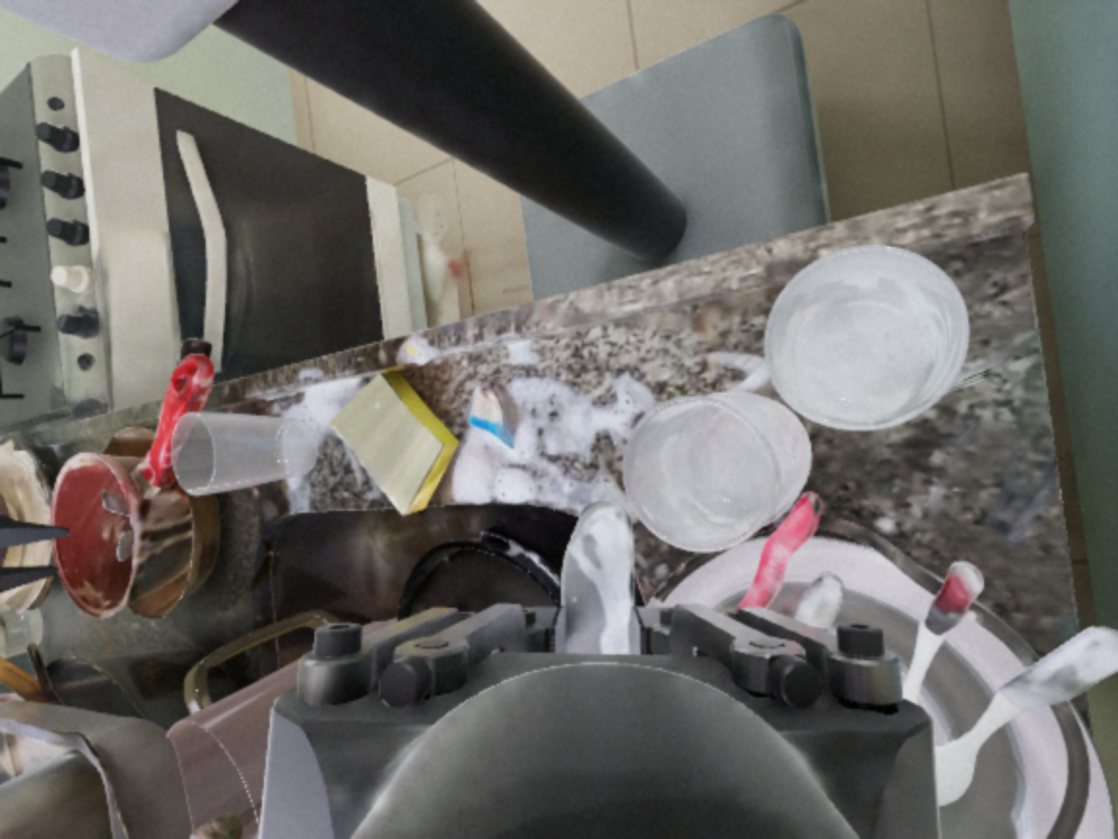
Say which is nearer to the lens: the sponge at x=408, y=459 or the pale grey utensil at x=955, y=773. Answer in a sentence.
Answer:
Looking at the sponge at x=408, y=459 and the pale grey utensil at x=955, y=773, the camera sits closer to the pale grey utensil.
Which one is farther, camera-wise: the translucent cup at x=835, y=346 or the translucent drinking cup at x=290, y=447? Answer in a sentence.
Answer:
Of the translucent cup at x=835, y=346 and the translucent drinking cup at x=290, y=447, the more distant from the viewpoint is the translucent drinking cup.
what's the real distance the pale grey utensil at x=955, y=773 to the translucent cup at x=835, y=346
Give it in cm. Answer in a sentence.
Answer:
The segment joining the pale grey utensil at x=955, y=773 and the translucent cup at x=835, y=346 has a length of 21.8 cm.
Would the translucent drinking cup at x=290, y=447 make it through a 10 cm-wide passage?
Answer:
yes
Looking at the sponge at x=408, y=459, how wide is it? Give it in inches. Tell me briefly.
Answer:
Measured across, the sponge at x=408, y=459 comes to 3.0 in.
